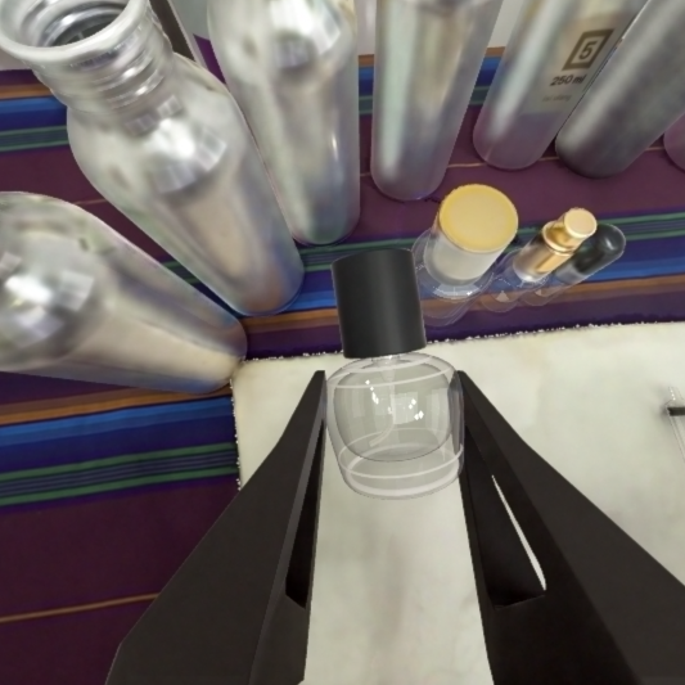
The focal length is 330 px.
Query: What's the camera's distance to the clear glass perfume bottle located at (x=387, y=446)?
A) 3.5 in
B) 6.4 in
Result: A
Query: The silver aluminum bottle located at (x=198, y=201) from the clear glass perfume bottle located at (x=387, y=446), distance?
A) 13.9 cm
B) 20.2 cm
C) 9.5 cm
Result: C
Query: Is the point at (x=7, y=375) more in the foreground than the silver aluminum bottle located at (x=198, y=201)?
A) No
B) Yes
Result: A
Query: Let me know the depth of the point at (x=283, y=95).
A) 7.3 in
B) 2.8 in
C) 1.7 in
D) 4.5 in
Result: D
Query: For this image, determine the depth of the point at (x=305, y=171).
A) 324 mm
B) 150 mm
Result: B
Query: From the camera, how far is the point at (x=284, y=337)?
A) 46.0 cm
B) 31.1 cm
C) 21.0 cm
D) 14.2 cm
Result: C
